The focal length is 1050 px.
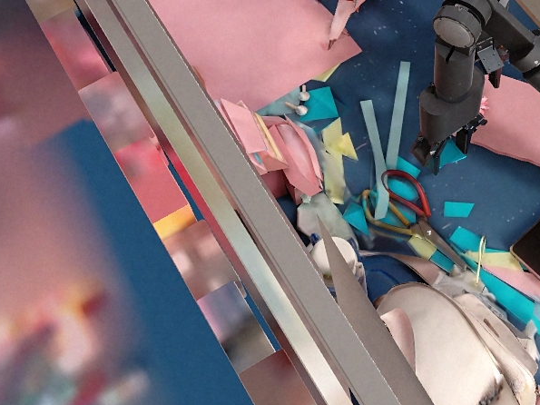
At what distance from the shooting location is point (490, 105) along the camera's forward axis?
64.81 inches

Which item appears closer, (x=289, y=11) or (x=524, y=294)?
(x=524, y=294)

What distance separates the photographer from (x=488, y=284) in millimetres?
1529

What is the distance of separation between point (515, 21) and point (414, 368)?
0.423 metres

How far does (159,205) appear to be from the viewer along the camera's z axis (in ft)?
4.953

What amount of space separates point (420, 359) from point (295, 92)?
1.989 ft

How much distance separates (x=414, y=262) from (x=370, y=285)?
0.073 m

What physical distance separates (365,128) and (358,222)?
0.544ft

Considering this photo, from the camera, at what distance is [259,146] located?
145.8 cm

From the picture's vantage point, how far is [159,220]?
150.1cm

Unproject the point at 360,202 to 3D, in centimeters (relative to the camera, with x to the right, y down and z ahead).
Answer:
(14.0, -0.1, 161.1)

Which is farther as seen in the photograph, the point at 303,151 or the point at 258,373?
the point at 303,151

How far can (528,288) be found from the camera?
1.518 metres

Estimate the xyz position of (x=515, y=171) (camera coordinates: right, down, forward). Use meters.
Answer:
(0.379, -0.048, 1.600)

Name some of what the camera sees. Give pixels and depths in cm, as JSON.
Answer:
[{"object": "pink folded paper", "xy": [296, 152], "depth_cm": 155.3}, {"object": "box", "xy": [243, 337], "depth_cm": 143.4}]

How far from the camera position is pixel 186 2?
5.862 feet

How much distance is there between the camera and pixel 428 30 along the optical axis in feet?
5.655

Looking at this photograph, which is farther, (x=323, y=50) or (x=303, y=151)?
(x=323, y=50)
